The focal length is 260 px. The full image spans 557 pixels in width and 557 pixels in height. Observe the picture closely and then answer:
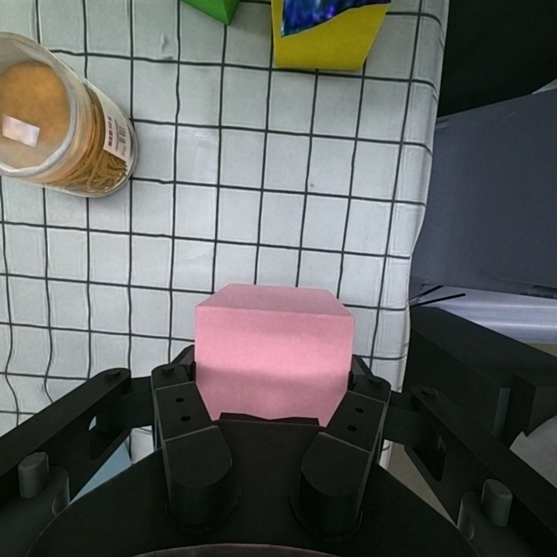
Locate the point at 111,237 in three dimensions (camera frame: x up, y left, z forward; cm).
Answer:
(3.7, 15.0, 23.7)

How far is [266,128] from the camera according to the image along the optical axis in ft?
0.72

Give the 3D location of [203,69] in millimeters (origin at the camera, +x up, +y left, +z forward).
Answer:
(172, 62, 217)

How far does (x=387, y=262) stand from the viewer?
23.4cm

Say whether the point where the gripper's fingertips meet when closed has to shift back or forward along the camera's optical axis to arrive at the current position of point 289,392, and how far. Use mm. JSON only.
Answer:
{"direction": "back", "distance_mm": 34}

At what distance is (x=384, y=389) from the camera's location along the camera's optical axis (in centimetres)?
9.9

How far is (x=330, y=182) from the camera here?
225mm

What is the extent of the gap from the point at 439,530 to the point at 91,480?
0.28m

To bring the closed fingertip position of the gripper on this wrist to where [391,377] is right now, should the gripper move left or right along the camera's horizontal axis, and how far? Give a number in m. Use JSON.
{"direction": "right", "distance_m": 0.110}

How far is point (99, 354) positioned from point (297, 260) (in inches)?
8.23

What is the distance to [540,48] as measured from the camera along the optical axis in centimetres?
30.0

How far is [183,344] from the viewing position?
0.815ft

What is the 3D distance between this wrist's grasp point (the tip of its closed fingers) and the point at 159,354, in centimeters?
15.2

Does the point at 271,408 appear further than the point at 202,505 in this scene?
Yes

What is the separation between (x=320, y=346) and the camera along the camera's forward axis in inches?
4.45

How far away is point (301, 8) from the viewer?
13.7cm

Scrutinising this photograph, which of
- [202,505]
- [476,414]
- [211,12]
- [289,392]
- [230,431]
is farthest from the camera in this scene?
[476,414]

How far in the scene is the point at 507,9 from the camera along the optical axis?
10.37 inches

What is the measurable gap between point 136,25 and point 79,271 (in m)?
0.21

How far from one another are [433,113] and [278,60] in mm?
136

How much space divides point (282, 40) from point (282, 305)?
0.19 meters

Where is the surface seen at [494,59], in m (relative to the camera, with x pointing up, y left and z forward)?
(0.267, -0.263, 0.321)

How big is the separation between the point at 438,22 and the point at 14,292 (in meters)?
0.43

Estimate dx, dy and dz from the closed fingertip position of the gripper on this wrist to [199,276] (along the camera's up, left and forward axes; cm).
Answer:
(4.6, 6.9, 9.0)

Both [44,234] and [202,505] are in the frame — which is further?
[44,234]

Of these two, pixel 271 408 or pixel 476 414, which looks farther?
pixel 476 414

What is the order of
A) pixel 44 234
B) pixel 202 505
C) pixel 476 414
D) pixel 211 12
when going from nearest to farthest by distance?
pixel 202 505 → pixel 211 12 → pixel 44 234 → pixel 476 414
